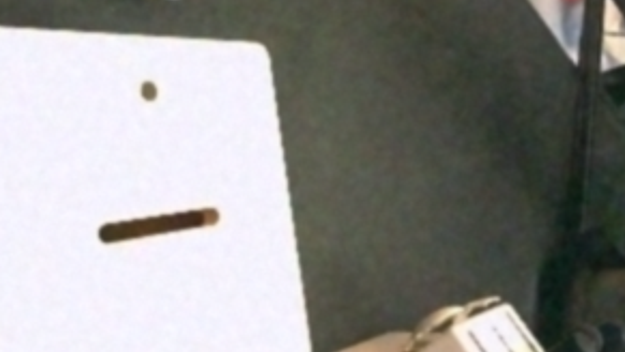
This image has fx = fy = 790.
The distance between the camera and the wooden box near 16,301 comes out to 25.7cm.
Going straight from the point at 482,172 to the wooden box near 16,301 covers 53.8cm.
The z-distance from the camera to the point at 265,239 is 34.8cm.
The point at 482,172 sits 73.1cm from the camera.
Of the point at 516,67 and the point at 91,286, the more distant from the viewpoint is the point at 516,67.
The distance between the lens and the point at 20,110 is 26.5cm.
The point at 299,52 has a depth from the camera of 55.3cm.
